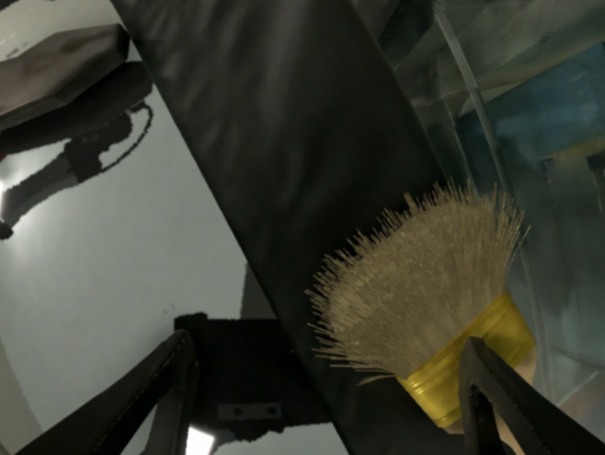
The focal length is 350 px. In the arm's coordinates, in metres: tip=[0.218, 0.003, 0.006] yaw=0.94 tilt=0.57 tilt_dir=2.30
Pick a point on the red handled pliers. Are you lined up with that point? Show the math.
Red handled pliers: pixel (29, 72)
Going straight down, the gripper lands at: (324, 343)
Gap right in the image ≈ -0.105 m
Gap up in the image ≈ 0.087 m
Image right, in the arm's axes = (cos(yaw), sin(yaw)) = (cos(0.94), sin(0.94)) = (0.590, 0.808)
Image up, in the arm's axes = (-sin(yaw), cos(yaw)) = (-0.808, 0.590)
Move = gap right × image right + gap up × image up = -0.105 × (0.590, 0.808) + 0.087 × (-0.808, 0.590) = (-0.132, -0.034) m
New position = tip + move = (0.218, 0.003) + (-0.132, -0.034) = (0.086, -0.031) m
Length of the move = √((-0.132)² + (-0.034)²) = 0.136 m
Lined up (within 0.02 m)? 0.136 ≥ 0.02, so no
